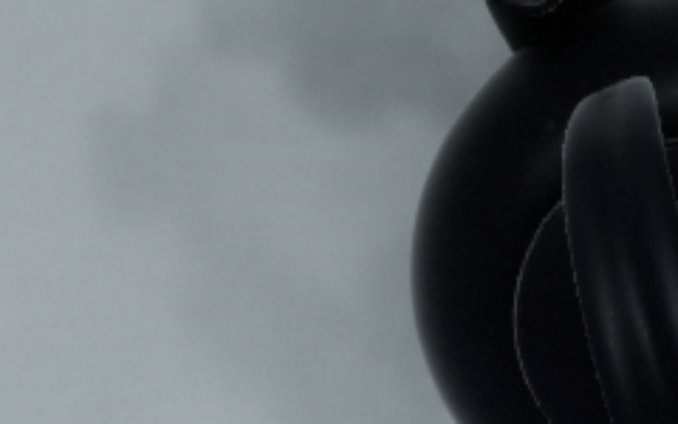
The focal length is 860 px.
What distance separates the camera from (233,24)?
27.7 centimetres

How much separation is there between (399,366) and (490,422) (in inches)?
3.66

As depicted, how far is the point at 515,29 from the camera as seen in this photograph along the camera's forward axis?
19.2 centimetres

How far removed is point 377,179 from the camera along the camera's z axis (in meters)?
0.270

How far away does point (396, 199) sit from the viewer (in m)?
0.268

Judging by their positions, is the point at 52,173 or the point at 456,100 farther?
the point at 52,173

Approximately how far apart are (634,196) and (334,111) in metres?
0.169

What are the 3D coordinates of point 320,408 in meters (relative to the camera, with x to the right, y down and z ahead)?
(-0.006, 0.067, 0.288)

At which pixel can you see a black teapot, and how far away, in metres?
[569,1], 0.183 metres

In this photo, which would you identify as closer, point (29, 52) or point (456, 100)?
point (456, 100)

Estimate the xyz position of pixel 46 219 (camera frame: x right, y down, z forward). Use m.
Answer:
(-0.102, 0.003, 0.311)

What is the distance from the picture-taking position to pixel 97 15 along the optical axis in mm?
292

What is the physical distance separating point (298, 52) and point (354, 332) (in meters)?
0.090

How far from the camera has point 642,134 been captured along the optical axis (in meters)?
0.116

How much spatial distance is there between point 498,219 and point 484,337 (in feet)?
0.084

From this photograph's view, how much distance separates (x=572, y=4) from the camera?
0.602ft

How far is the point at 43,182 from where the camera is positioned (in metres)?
0.309
